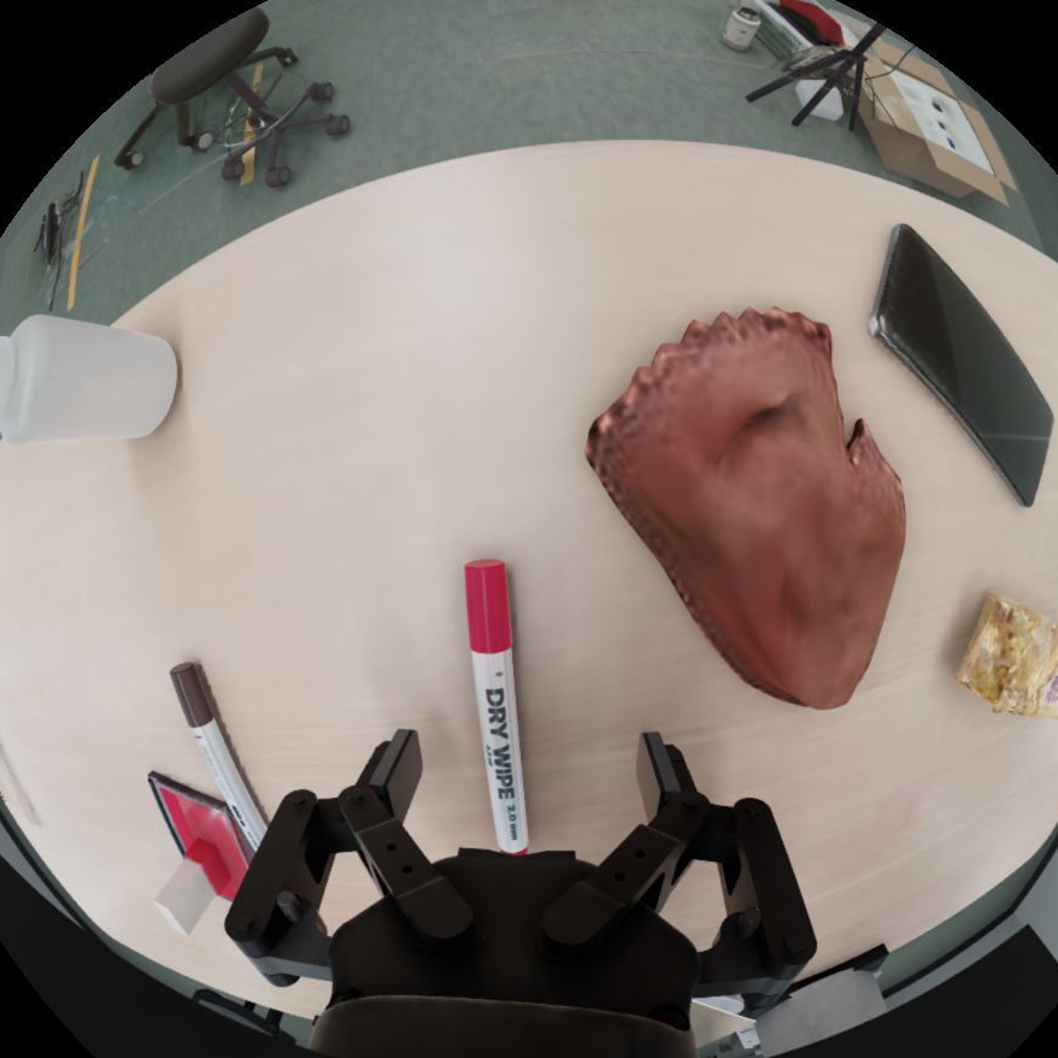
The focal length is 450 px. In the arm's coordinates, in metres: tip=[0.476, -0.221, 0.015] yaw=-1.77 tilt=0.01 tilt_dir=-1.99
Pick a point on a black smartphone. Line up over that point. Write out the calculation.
Black smartphone: pixel (987, 382)
Going straight down, the gripper lands at: (530, 716)
Offset right in the image ≈ 0.236 m
Offset up in the image ≈ 0.170 m
Image right, in the arm's axes = (cos(yaw), sin(yaw)) = (cos(-1.77), sin(-1.77)) = (-0.198, -0.980)
Image up, in the arm's axes = (-sin(yaw), cos(yaw)) = (0.980, -0.198)
Move = offset right × image right + offset up × image up = 0.236 × (-0.198, -0.980) + 0.170 × (0.980, -0.198) = (0.120, -0.265) m
Target = tip + move = (0.476, -0.221) + (0.120, -0.265) = (0.596, -0.486) m
Length of the move = √(0.120² + (-0.265)²) = 0.291 m
Lined up to begin with (within 0.02 m)? 0.291 ≥ 0.02, so no
